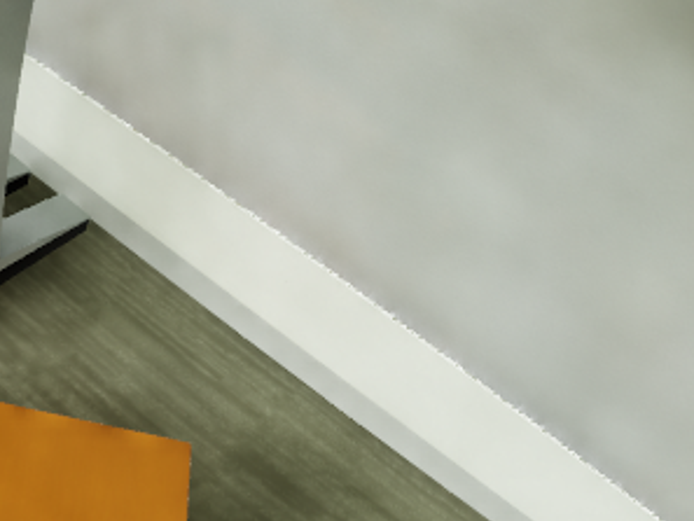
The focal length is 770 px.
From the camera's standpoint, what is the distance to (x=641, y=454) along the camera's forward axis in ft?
2.860

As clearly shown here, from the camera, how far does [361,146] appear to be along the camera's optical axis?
0.854m

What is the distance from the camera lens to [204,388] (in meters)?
0.965

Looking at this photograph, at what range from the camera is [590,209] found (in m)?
0.765

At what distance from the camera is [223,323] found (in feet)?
3.460

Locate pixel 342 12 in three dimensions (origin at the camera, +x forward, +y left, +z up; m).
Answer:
(0.785, 0.003, 0.262)

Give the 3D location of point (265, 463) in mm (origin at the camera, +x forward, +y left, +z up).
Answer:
(925, 100, -252)

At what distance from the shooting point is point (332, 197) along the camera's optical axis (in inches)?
35.58

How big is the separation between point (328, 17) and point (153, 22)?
9.52 inches

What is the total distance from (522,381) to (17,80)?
2.172 ft

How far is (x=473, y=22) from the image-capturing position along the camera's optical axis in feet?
2.389

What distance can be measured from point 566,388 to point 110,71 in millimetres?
703

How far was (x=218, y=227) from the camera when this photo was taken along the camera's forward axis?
1004 mm

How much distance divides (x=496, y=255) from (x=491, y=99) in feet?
0.587

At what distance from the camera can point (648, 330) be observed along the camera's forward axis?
79.6 centimetres

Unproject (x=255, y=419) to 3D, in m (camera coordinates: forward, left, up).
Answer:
(0.966, 0.116, -0.204)

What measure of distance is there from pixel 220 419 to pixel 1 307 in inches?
12.57
